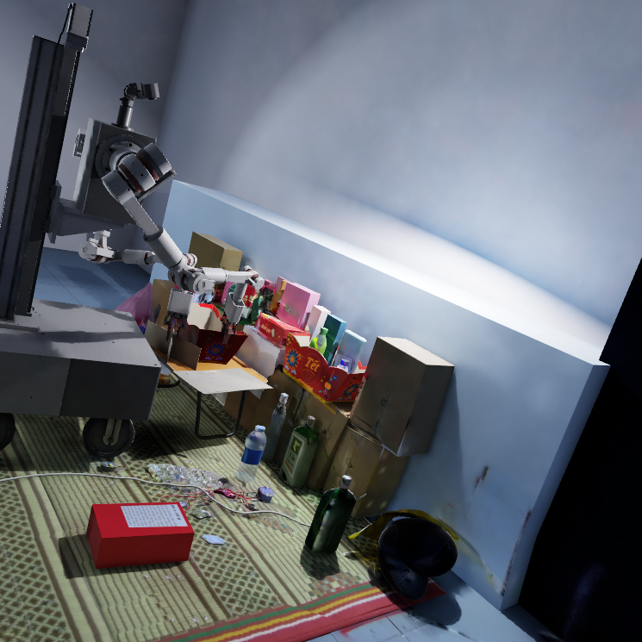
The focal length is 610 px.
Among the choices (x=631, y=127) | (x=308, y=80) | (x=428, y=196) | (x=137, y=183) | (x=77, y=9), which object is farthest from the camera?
(x=308, y=80)

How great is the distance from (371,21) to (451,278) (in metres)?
1.492

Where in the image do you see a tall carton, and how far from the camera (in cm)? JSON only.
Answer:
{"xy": [419, 393], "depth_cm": 202.6}

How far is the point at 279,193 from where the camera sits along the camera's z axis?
3.666 m

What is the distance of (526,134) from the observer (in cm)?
245.9

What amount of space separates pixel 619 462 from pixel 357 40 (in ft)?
8.200

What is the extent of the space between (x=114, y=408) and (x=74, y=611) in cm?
66.3

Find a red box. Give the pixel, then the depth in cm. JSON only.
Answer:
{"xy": [145, 522], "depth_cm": 167.9}

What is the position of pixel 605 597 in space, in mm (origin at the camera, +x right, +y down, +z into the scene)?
(835, 813, 1787)

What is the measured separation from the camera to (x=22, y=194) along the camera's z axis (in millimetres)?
1845

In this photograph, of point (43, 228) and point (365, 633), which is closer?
point (365, 633)

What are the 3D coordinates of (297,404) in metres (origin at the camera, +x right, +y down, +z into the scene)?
(-0.091, 0.328, 2.392)

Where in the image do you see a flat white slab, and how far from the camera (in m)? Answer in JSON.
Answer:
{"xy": [242, 382], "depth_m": 2.374}

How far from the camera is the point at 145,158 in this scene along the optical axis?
5.302 feet

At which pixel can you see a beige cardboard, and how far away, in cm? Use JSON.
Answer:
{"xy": [158, 336], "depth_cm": 245.9}

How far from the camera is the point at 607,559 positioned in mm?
1791

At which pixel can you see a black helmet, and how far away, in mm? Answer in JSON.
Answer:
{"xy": [433, 547], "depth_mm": 1848}

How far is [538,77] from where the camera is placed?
7.994 ft

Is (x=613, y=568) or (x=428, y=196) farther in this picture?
(x=428, y=196)

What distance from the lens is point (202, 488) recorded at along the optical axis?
6.852ft

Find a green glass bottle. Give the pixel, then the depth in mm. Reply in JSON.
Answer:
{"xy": [333, 509], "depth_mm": 1873}

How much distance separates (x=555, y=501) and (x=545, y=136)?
4.544ft

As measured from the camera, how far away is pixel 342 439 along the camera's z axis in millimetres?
2254
